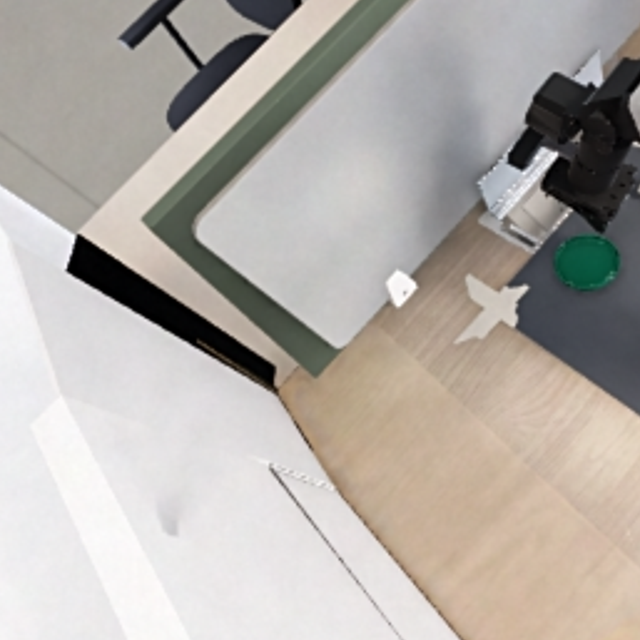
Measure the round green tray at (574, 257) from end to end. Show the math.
Actual size ≈ 9.2 cm
Endpoints: (558, 276), (614, 248)
Apparent size = sqrt((614 - 558)^2 + (276 - 248)^2) = 63 px
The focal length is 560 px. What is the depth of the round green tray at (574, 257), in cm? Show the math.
Depth = focal length * actual size / apparent size = 560 * 9.2 / 63 = 81.8 cm
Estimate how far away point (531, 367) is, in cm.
79.8
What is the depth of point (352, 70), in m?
0.61
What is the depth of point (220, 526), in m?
0.43
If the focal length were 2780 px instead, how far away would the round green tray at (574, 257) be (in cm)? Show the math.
Depth = focal length * actual size / apparent size = 2780 * 9.2 / 63 = 406.0 cm
